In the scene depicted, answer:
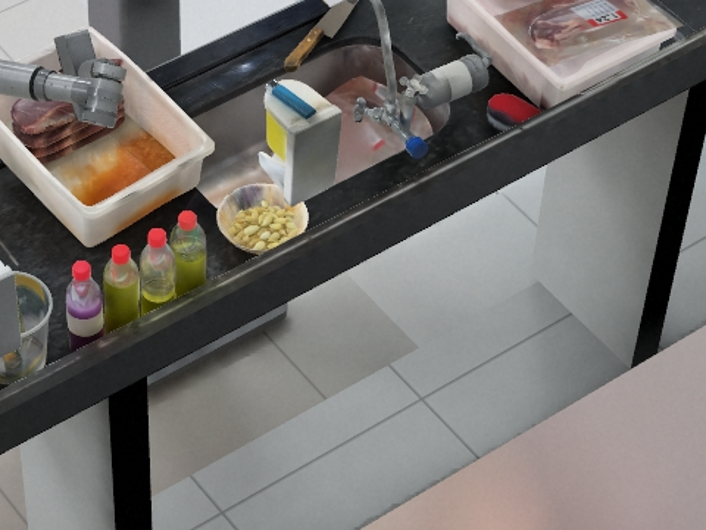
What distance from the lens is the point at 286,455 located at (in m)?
4.985

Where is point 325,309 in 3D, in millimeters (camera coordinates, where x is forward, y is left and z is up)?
(5267, 62, -102)

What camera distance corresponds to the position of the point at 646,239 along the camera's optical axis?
16.099 ft

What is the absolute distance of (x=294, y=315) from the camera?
17.228 feet

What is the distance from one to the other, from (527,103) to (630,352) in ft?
3.117

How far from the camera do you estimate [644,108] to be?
4.466 metres

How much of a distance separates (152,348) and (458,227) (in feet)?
5.394

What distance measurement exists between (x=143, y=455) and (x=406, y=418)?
1.035 m

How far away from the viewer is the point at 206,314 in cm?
397.6

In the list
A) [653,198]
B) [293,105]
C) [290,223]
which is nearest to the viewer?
[293,105]

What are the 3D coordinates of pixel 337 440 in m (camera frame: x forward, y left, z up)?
(5.018, 0.033, -0.380)

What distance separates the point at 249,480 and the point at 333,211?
0.898 meters

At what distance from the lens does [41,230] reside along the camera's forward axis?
419.3 cm

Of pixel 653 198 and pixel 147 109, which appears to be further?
pixel 653 198

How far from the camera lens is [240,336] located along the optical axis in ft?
16.914

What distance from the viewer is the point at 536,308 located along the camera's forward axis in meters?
5.298

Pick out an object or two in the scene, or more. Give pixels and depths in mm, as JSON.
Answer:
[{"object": "raw steak", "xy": [27, 140], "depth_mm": 4236}, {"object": "water filter", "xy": [436, 83], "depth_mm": 4065}]

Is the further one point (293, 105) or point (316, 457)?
point (316, 457)
